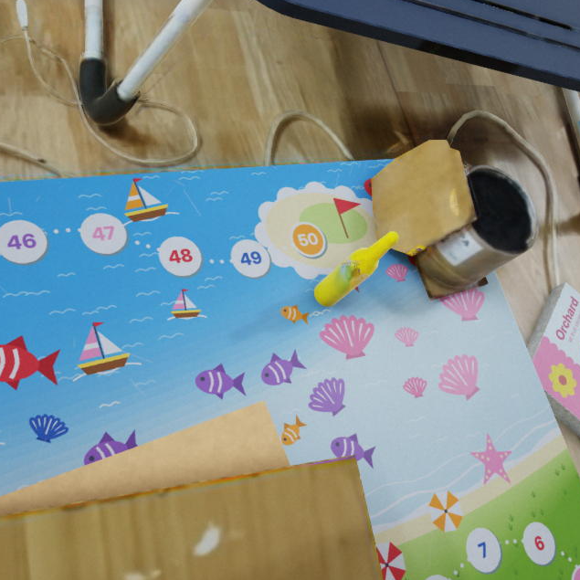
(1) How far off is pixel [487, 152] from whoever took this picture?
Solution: About 0.896 m from the camera.
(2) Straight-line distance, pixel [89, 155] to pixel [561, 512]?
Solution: I'd say 0.508 m.
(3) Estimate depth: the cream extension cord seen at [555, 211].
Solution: 0.897 m or so.
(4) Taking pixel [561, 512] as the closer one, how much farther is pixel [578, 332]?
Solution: Roughly 0.450 m farther from the camera.
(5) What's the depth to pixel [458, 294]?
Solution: It's 0.383 m away.
